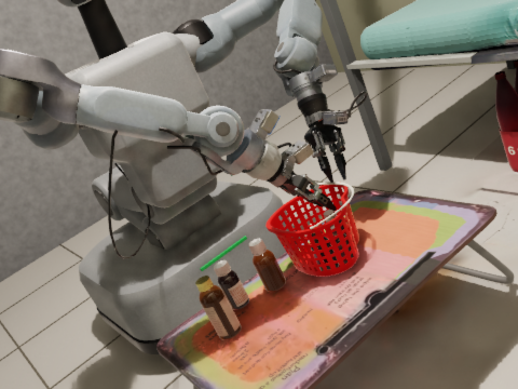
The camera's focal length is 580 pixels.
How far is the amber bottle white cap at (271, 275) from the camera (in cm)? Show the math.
True size ≈ 8.8 cm
Opposite edges: (261, 254), (278, 289)
Size in pixels = √((278 - 261)² + (289 - 254)²) = 39 px
Distance from the camera = focal length × true size / size in pixels = 580 × 8.8 / 39 = 130.9 cm
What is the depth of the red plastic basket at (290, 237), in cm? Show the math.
True size ≈ 17.0 cm
Opposite edges: (289, 256), (351, 210)
Size in pixels = √((351 - 289)² + (256 - 210)²) = 77 px
Distance from the camera = focal length × true size / size in pixels = 580 × 17.0 / 77 = 128.1 cm
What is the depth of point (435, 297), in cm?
146.5
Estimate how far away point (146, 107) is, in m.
1.00
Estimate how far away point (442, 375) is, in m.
1.23
